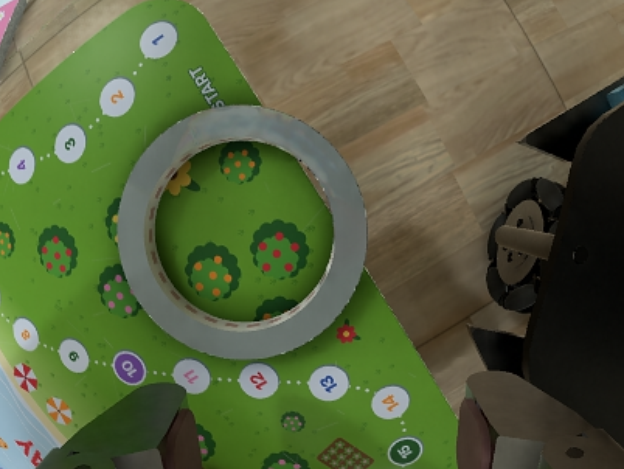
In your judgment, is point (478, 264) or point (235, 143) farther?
point (478, 264)

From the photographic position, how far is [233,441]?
20.4 centimetres

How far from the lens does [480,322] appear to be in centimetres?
49.5

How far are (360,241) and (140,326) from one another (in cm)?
11.9

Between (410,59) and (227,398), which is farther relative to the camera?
(410,59)

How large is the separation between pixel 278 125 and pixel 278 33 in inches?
13.71

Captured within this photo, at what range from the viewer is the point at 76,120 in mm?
186

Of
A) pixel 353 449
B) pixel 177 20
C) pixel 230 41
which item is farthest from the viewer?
pixel 230 41

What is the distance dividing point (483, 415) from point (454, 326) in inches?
16.28

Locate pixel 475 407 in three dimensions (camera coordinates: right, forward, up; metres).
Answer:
(0.051, 0.114, -0.054)

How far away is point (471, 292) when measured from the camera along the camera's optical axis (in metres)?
0.491

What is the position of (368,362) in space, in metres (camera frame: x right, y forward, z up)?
(0.028, 0.199, -0.064)

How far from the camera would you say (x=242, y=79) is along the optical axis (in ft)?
0.607

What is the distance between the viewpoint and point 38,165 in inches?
7.42

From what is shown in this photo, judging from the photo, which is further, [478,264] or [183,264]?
[478,264]

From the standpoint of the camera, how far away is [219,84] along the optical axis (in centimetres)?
18.5

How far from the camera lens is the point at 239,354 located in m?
0.183

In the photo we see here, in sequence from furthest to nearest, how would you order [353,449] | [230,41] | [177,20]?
1. [230,41]
2. [353,449]
3. [177,20]

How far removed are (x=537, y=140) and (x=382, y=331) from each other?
0.879ft

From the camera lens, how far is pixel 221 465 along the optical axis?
0.673ft

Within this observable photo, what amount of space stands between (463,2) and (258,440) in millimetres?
531

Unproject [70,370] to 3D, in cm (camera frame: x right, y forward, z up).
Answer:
(-13.8, 20.0, -7.7)

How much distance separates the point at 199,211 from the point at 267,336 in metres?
0.066
